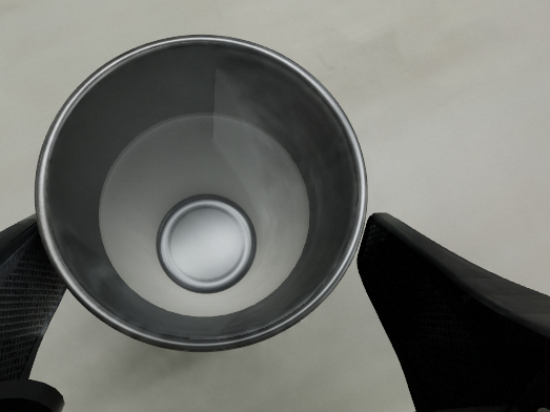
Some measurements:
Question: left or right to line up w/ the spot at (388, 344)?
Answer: right

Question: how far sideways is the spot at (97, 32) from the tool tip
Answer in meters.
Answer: left: 0.082 m

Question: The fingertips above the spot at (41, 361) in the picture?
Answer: yes

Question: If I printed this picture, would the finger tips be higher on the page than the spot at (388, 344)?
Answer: yes

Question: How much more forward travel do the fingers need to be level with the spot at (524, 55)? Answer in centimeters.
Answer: 17.2 cm

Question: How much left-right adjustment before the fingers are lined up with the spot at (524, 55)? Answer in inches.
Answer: right: 8.8 in

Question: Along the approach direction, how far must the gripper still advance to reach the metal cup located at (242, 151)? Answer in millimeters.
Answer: 27 mm

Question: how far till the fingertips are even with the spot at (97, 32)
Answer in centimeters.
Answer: 17.7 cm

